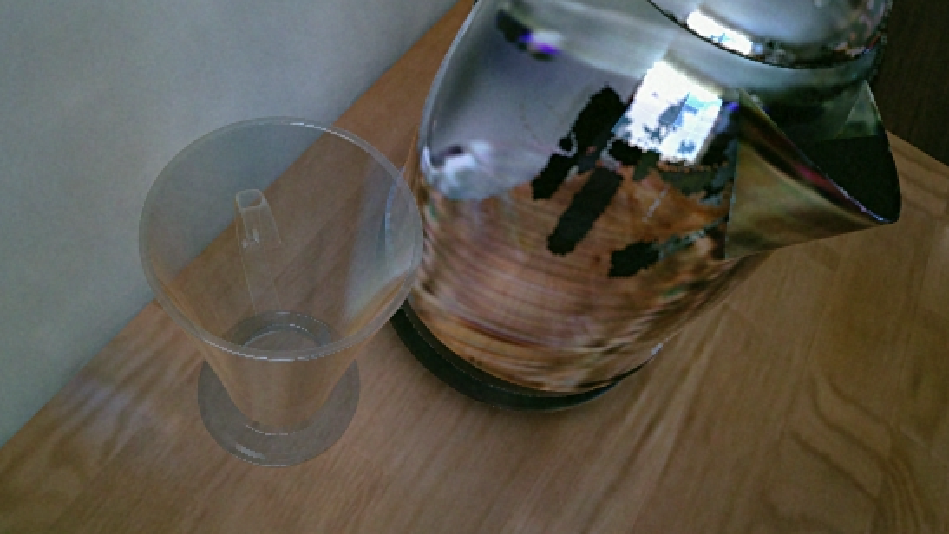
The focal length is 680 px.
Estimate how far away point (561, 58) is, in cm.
18.5
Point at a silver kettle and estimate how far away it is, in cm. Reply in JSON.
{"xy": [587, 149], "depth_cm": 18.9}
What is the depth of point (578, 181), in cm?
19.5
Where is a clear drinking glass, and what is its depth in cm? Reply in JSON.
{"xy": [280, 345], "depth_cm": 28.8}
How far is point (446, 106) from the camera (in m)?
0.233
